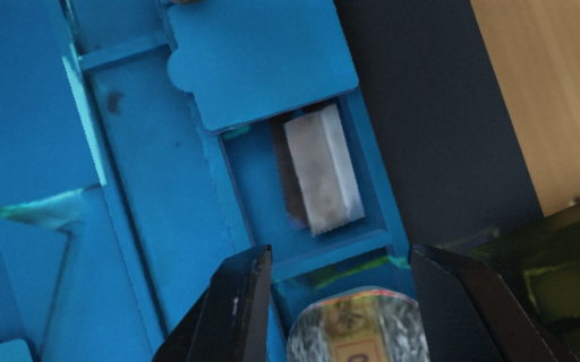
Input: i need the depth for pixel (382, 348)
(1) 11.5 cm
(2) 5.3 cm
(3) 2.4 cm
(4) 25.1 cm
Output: (1)
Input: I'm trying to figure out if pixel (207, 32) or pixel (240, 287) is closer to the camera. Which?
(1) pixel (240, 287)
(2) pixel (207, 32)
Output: (1)
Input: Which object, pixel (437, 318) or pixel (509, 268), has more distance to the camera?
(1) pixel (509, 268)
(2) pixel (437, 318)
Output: (1)
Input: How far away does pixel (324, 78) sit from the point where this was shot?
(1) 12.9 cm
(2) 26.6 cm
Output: (1)
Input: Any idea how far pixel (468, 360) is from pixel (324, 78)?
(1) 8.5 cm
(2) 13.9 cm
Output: (1)
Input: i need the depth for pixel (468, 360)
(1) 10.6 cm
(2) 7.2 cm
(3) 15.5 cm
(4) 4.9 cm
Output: (2)
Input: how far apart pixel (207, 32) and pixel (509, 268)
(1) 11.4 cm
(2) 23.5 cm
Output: (1)
